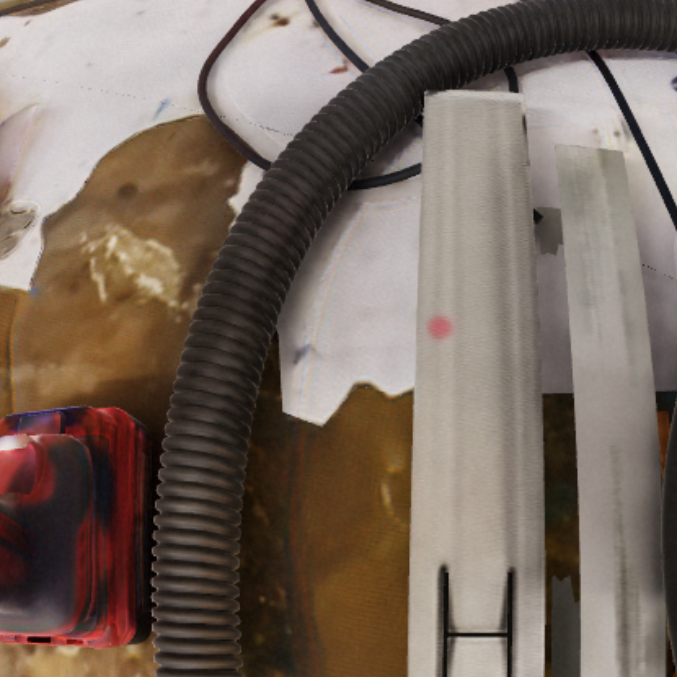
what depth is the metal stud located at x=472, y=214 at Maybe 275 mm.
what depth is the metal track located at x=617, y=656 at Maybe 194 mm.
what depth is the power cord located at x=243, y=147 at Maybe 373 mm.
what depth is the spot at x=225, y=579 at Maybe 249 mm.
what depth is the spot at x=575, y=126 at Maybe 358 mm.
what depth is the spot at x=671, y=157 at Maybe 342 mm.
